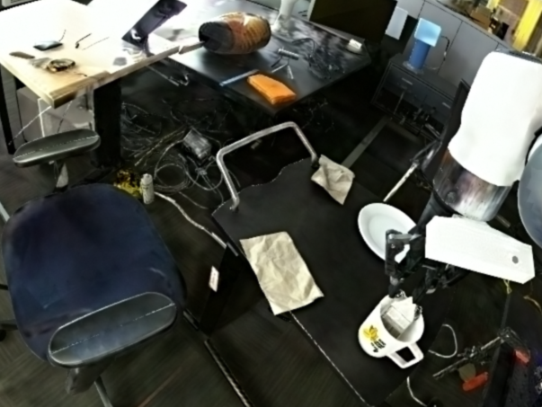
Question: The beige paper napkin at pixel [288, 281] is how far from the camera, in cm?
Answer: 63.4 cm

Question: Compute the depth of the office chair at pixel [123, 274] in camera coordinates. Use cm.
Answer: 78.9 cm

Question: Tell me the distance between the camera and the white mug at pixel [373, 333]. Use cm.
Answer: 54.4 cm

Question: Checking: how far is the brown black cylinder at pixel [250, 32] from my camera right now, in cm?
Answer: 161.8 cm

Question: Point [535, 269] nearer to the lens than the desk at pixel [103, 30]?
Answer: yes

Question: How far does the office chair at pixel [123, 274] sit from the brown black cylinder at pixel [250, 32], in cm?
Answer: 134.8 cm

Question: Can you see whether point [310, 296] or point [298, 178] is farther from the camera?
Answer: point [298, 178]

